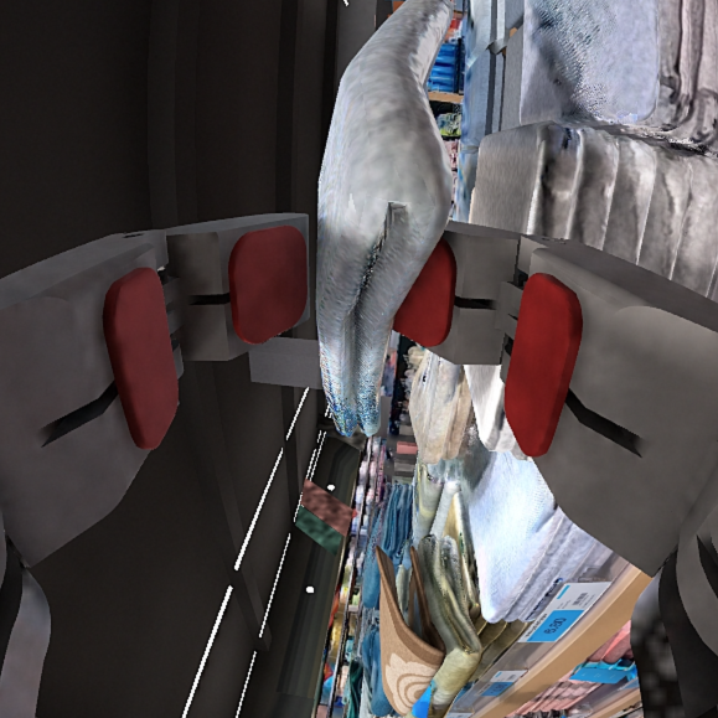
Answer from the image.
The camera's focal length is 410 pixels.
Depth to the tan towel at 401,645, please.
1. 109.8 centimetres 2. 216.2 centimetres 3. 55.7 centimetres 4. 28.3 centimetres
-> 4
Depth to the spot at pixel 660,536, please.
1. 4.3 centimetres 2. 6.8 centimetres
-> 1
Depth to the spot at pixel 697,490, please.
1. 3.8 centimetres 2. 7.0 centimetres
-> 1
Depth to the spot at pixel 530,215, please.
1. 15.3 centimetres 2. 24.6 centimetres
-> 1
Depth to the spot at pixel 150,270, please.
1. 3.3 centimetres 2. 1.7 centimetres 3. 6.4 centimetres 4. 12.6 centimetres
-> 3
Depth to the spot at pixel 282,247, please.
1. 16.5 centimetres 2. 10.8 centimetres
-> 2
